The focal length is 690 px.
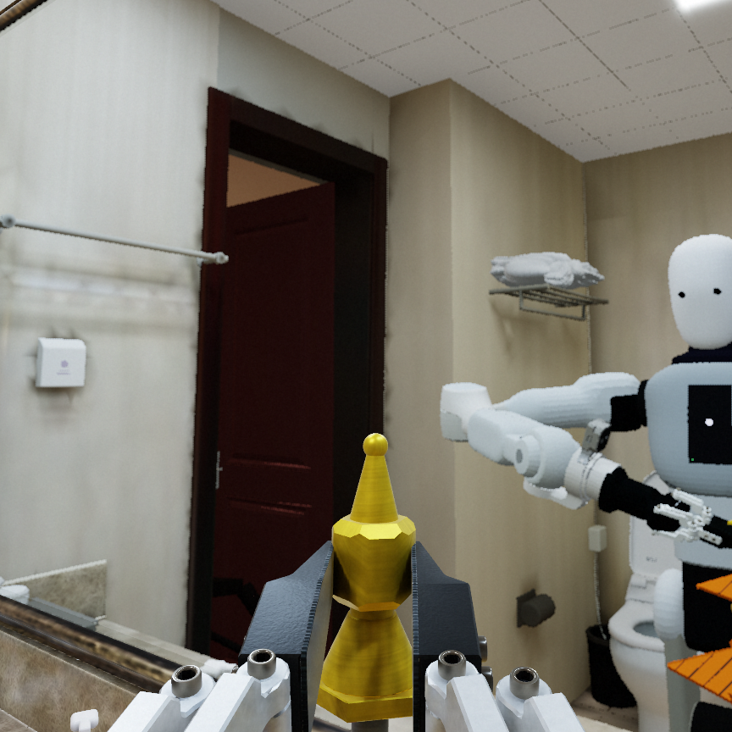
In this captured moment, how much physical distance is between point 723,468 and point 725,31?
333 mm

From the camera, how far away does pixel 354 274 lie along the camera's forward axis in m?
0.739

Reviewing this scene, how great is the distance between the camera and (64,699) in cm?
111.5

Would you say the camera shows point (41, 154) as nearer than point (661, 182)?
No

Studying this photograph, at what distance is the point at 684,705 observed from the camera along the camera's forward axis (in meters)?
0.522

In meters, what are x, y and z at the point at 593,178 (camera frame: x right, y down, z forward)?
(0.194, -0.160, 0.567)

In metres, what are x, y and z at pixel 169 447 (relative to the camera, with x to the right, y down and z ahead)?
(-0.257, 0.105, 0.942)

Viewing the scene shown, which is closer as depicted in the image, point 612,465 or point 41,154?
point 612,465

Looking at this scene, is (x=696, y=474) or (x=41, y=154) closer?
(x=696, y=474)

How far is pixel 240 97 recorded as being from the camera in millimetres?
870

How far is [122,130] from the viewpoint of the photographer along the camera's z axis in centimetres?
104.5

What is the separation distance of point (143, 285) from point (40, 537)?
1.515 ft

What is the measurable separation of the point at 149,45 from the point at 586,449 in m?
0.860

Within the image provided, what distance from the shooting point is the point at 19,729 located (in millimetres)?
1178

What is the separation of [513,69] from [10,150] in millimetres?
1044

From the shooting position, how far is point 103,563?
3.390 ft

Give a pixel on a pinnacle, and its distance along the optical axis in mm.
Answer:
(374, 531), 185 mm

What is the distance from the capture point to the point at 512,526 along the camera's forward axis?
2.016 ft
